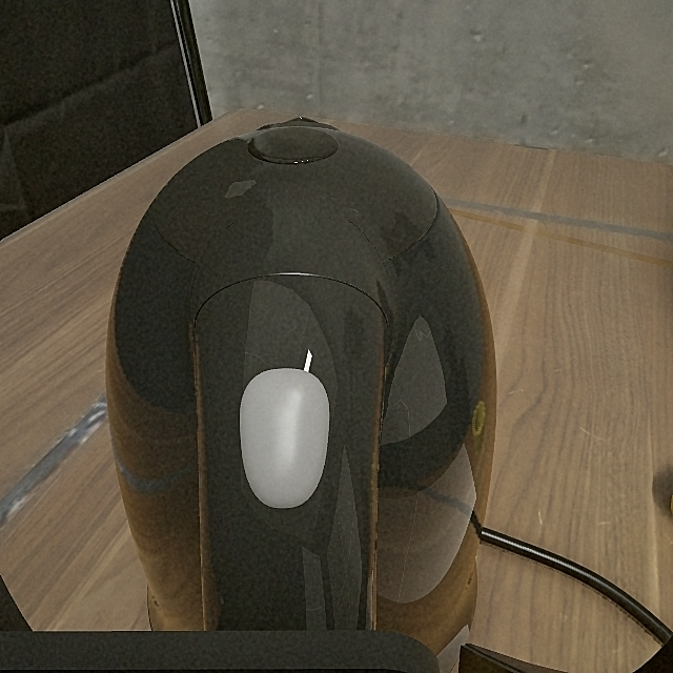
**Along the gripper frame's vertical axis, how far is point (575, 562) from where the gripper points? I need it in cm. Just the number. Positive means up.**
-9.0

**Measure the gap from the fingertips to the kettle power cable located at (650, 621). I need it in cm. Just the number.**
20.8

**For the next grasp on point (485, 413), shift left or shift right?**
right

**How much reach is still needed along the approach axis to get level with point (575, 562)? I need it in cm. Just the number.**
14.0

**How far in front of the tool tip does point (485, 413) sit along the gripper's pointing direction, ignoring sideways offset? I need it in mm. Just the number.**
52

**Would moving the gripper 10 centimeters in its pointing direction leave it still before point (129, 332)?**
no

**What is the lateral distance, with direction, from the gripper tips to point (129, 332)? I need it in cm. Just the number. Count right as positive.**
-6.1

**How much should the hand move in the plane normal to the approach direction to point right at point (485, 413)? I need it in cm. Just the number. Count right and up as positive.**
4.6, 4.5

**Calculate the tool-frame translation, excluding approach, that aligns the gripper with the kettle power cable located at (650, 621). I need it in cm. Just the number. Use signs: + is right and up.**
15.3, -9.5

